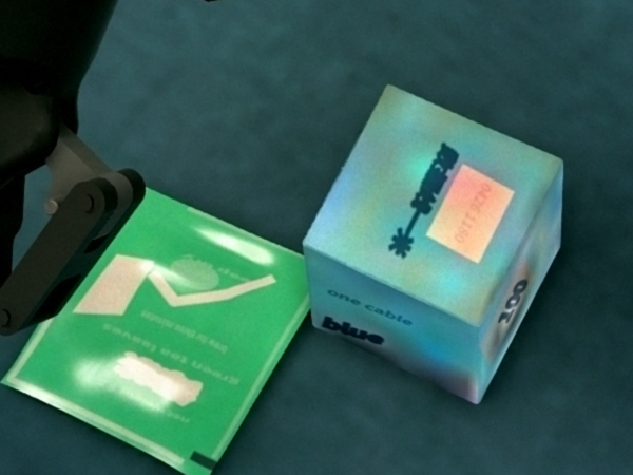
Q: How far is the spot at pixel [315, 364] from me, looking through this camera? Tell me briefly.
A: Estimated at 0.820 m.
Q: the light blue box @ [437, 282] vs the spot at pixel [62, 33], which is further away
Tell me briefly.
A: The light blue box @ [437, 282].
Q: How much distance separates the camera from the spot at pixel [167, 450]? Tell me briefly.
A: Close to 0.801 m.
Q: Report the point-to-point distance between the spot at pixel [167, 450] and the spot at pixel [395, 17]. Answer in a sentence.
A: I get 0.211 m.
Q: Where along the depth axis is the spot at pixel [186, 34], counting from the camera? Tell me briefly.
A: Approximately 0.885 m.
